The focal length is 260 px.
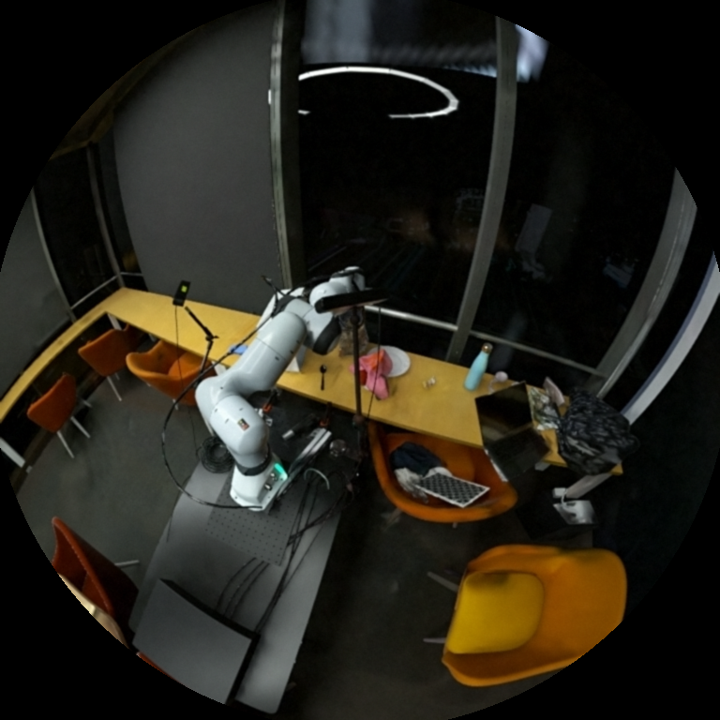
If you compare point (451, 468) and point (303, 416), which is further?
point (451, 468)

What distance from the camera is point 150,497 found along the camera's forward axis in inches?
48.41

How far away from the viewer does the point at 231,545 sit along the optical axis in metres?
0.607

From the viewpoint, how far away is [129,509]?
110.7 centimetres

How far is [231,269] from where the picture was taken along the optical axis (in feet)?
4.832

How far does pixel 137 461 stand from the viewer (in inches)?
55.48

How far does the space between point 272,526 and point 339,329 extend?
0.670 metres

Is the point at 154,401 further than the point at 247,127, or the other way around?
the point at 154,401

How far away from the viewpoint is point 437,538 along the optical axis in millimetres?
1226

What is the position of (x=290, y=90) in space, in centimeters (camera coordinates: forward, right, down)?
(70.9, -34.2, -131.8)

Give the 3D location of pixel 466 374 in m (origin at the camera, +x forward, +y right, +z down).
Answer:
(1.239, 0.549, 0.075)

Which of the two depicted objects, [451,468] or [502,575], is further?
[451,468]

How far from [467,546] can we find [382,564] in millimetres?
532

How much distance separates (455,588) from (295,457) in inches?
48.61

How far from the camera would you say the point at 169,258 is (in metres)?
1.618

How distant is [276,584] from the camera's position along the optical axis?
0.540m

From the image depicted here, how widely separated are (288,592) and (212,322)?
64.10 inches
